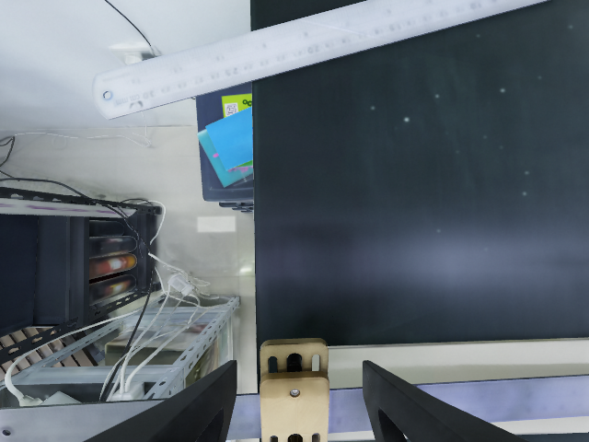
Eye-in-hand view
Is the ruler at (278, 40) further back in the scene than the red-orange rounded container at (109, 261)? -> Nope.
The dark rounded container at (119, 242) vs the point at (354, 50): is the first one farther from the camera? -> Yep.
What's the depth to the point at (550, 404) (mm)? -> About 103 mm.
